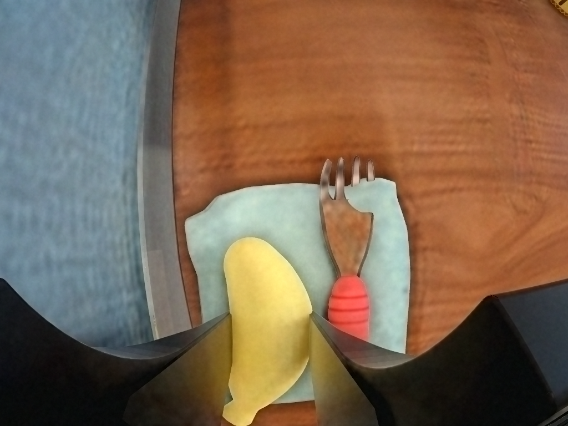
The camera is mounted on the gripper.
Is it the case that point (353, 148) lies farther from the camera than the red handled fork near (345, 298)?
yes
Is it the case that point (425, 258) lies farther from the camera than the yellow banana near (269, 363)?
yes
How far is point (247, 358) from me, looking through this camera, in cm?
10.7 centimeters, roughly.
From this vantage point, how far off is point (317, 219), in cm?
Point (317, 219) sits about 12.9 centimeters away.
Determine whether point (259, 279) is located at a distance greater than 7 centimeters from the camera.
yes
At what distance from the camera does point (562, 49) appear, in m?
About 0.131 meters from the camera.
